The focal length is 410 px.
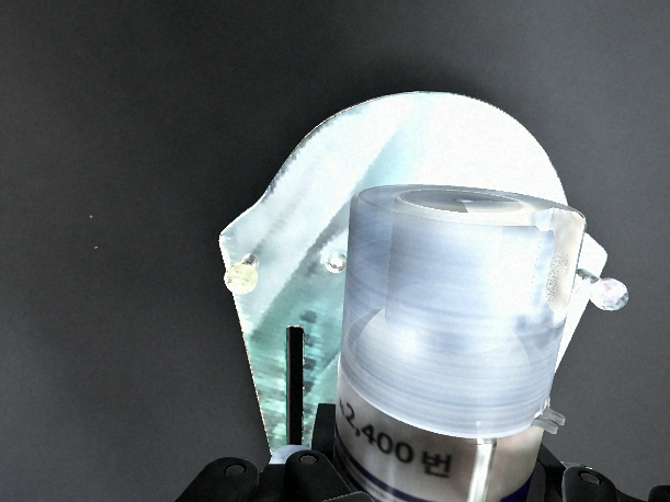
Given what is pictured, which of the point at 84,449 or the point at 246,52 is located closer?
the point at 246,52

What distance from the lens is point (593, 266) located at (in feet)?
0.650

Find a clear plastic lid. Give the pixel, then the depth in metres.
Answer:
(430,345), 0.090 metres

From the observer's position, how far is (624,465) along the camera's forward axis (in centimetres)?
26.2

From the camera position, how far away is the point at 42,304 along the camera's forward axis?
0.229 meters

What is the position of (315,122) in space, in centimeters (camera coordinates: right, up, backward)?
(-1.0, 6.2, -19.7)

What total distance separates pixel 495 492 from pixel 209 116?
0.609 ft

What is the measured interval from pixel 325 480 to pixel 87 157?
0.189m

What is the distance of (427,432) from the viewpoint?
0.096 m

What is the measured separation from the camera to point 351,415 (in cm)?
11.1

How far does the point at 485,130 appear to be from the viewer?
179 mm

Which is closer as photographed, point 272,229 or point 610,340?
point 272,229

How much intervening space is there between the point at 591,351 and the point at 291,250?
0.599ft

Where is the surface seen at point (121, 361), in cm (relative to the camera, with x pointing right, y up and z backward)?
(-12.6, -6.5, -24.1)

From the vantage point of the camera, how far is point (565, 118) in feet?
0.644

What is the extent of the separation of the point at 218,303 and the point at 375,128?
4.98 inches

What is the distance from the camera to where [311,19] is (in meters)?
0.184
